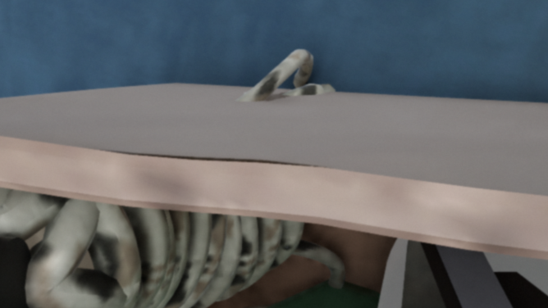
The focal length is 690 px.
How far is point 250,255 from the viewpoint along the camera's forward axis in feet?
0.442

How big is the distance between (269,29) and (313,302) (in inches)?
2.99

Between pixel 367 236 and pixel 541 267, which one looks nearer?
pixel 541 267

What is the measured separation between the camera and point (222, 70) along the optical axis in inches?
7.81

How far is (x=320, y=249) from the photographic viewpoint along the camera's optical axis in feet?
0.551

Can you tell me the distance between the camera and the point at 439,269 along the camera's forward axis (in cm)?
7.5

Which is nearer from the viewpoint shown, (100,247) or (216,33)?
(100,247)

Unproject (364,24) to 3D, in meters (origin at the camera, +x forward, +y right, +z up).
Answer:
(0.187, 0.024, 0.035)

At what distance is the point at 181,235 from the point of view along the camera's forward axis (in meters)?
0.111

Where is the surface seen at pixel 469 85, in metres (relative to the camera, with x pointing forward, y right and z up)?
(0.184, 0.052, 0.018)

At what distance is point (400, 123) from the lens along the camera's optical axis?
0.377 feet

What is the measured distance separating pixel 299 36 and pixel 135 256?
109 mm

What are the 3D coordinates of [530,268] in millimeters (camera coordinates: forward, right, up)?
(126, 47, -21)

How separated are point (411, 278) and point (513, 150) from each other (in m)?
0.020

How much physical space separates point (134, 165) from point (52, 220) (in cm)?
5.3

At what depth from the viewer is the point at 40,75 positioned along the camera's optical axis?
0.693 ft

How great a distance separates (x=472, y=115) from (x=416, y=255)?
66 mm

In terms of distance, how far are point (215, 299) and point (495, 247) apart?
0.103 m

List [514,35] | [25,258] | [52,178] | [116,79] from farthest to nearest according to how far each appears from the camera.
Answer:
[116,79], [514,35], [25,258], [52,178]

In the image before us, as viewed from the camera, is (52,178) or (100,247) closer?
(52,178)

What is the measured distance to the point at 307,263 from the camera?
19.7 cm

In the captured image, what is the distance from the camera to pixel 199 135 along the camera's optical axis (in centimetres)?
6.1

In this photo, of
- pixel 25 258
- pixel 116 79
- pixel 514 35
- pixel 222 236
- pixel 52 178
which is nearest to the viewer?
pixel 52 178
